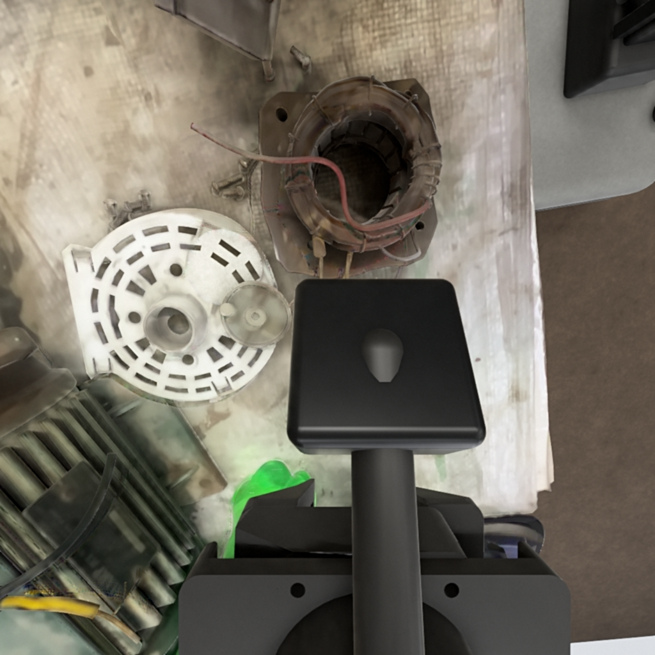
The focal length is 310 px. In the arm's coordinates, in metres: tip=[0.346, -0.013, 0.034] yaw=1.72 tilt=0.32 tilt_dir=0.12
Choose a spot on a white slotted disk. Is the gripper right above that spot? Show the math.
White slotted disk: pixel (201, 281)
Going straight down, the gripper lands at: (343, 421)
Gap right in the image ≈ -0.092 m
Gap up in the image ≈ 0.116 m
Image right, in the arm's axes = (cos(yaw), sin(yaw)) = (cos(1.72), sin(1.72)) = (-0.149, 0.989)
Image up, in the arm's axes = (-sin(yaw), cos(yaw)) = (-0.989, -0.149)
Move = gap right · image right + gap up · image up = -0.092 · (-0.149, 0.989) + 0.116 · (-0.989, -0.149) = (-0.101, -0.108) m
New position = tip + move = (0.346, -0.013) + (-0.101, -0.108) = (0.245, -0.121) m
Distance to move = √((-0.101)² + (-0.108)²) = 0.148 m
Lined up (within 0.02 m)? 0.148 ≥ 0.02, so no
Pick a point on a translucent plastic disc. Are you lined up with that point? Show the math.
Translucent plastic disc: pixel (244, 323)
Going straight down, the gripper lands at: (343, 421)
Gap right in the image ≈ -0.066 m
Gap up in the image ≈ 0.089 m
Image right, in the arm's axes = (cos(yaw), sin(yaw)) = (cos(1.72), sin(1.72)) = (-0.149, 0.989)
Image up, in the arm's axes = (-sin(yaw), cos(yaw)) = (-0.989, -0.149)
Move = gap right · image right + gap up · image up = -0.066 · (-0.149, 0.989) + 0.089 · (-0.989, -0.149) = (-0.078, -0.079) m
New position = tip + move = (0.346, -0.013) + (-0.078, -0.079) = (0.268, -0.092) m
Distance to move = √((-0.078)² + (-0.079)²) = 0.111 m
Lined up (within 0.02 m)? 0.111 ≥ 0.02, so no
